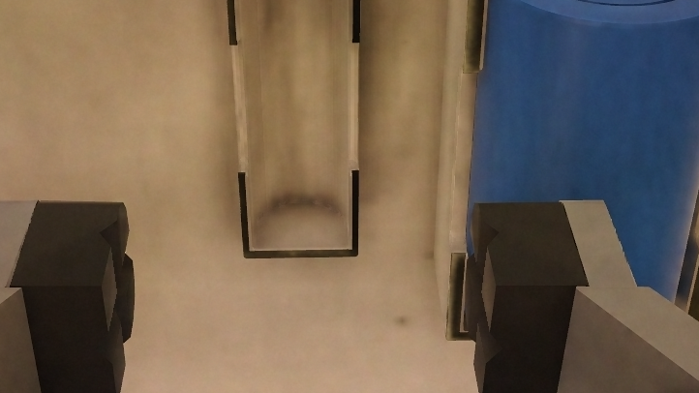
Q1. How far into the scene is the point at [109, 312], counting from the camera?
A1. 12.0 centimetres

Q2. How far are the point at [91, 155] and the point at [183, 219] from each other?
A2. 1.9 centimetres

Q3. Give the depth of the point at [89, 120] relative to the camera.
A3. 17.8 centimetres

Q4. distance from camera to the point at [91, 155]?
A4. 18.2 centimetres

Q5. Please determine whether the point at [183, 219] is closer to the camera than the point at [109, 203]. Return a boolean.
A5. false

